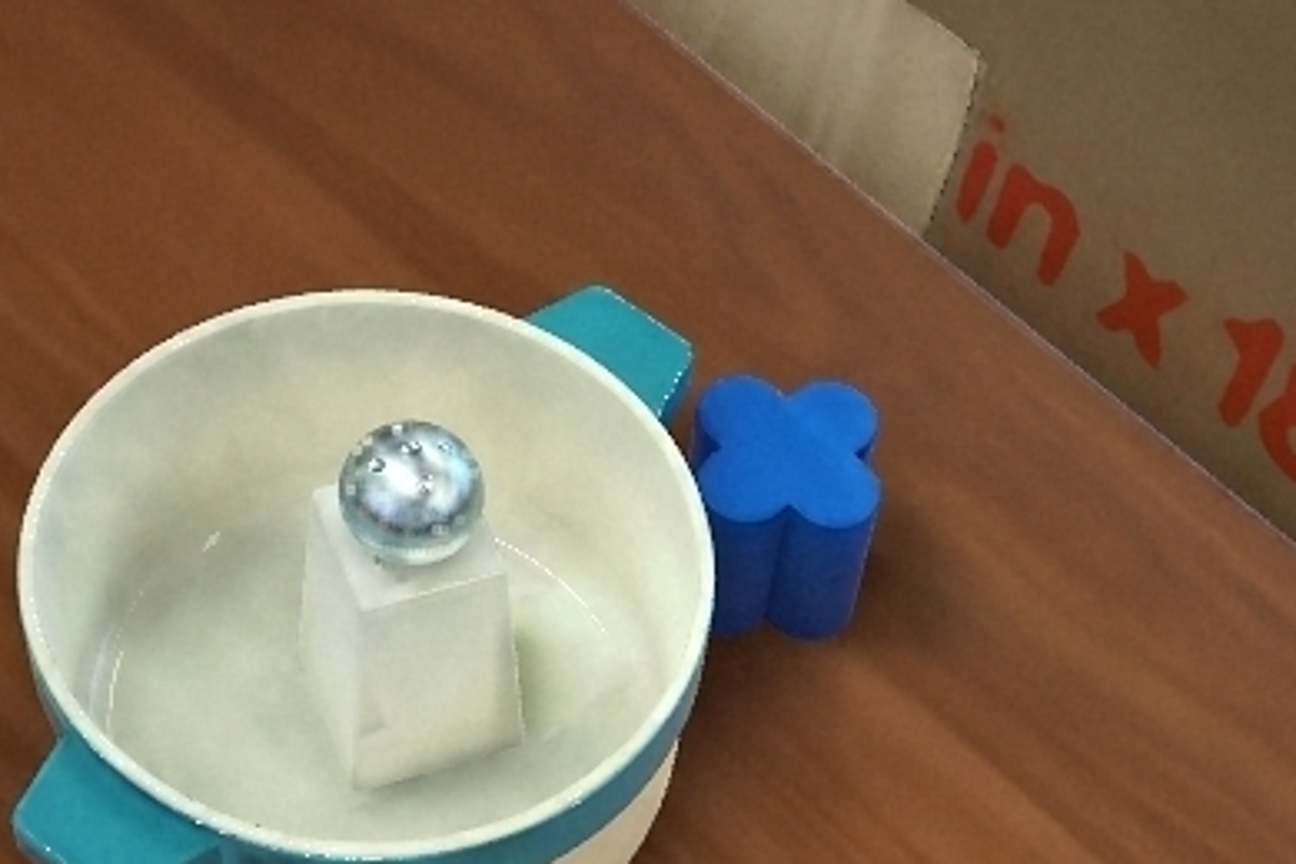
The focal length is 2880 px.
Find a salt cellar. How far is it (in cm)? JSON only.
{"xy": [380, 639], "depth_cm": 52.2}
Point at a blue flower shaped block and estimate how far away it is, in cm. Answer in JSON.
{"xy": [805, 559], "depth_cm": 56.8}
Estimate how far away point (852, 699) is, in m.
0.585
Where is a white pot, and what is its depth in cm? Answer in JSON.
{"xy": [167, 669], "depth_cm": 57.0}
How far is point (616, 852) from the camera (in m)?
0.535
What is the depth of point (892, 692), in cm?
58.7
